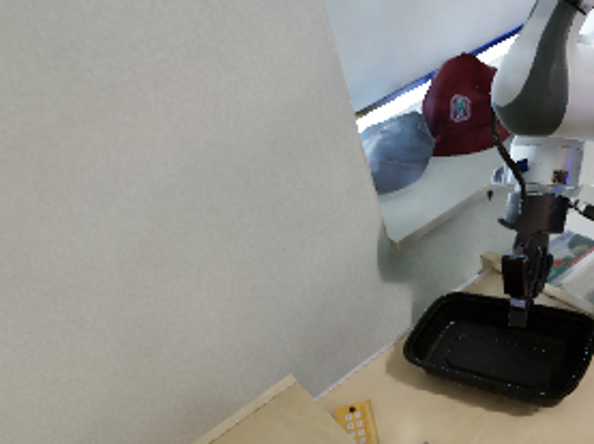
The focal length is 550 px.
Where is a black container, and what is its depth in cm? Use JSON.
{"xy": [447, 337], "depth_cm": 78.9}
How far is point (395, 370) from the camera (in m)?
0.777
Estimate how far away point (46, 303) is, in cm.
65.3
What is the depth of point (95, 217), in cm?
63.9
